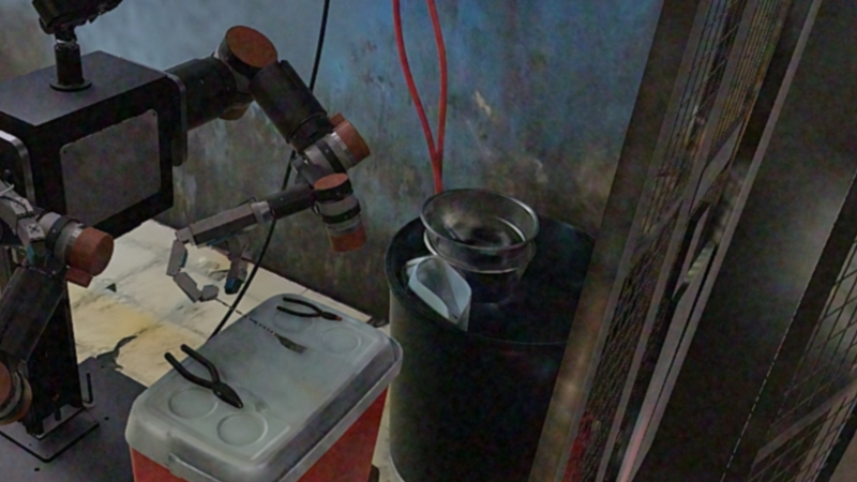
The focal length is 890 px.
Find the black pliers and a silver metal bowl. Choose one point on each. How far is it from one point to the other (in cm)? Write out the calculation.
Black pliers: pixel (222, 392), depth ≈ 142.0 cm
Silver metal bowl: pixel (495, 222), depth ≈ 250.9 cm
Difference in the image plane ≈ 68.5 cm
Depth difference = 250.9 − 142.0 = 108.9 cm
Distance = √(difference in the image plane² + depth difference²) = √(68.5² + 108.9²) = 128.7 cm
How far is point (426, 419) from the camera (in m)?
2.394
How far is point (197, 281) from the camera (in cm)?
341.5
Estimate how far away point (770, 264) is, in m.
2.403
